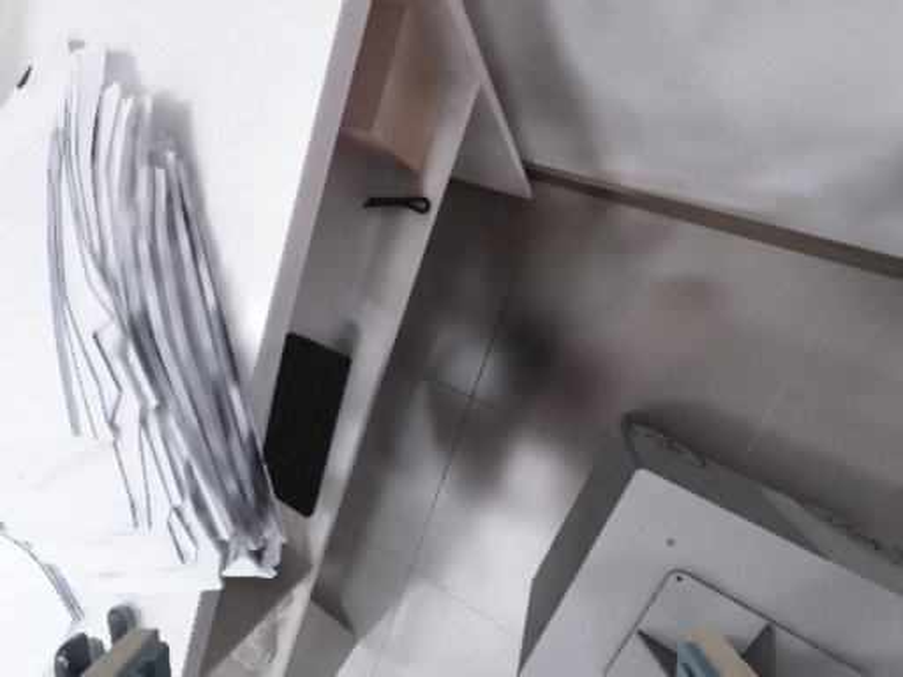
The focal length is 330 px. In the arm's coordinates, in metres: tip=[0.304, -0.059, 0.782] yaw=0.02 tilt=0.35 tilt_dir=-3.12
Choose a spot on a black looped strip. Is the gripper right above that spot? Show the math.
Black looped strip: at (420, 200)
Going straight down, the gripper lands at: (562, 331)
Gap right in the picture ~ -0.159 m
Gap up in the picture ~ 0.192 m
Picture right, in the arm's axes = (cos(yaw), sin(yaw)) = (cos(0.02), sin(0.02)) = (1.000, 0.020)
Picture up, in the arm's axes = (-sin(yaw), cos(yaw)) = (-0.020, 1.000)
Move = gap right * picture right + gap up * picture up = -0.159 * (1.000, 0.020) + 0.192 * (-0.020, 1.000) = (-0.163, 0.189) m
New position = tip + move = (0.304, -0.059) + (-0.163, 0.189) = (0.141, 0.130) m
Distance to move = sqrt((-0.163)**2 + 0.189**2) = 0.250 m
Lined up (within 0.02 m)? 0.250 >= 0.02, so no
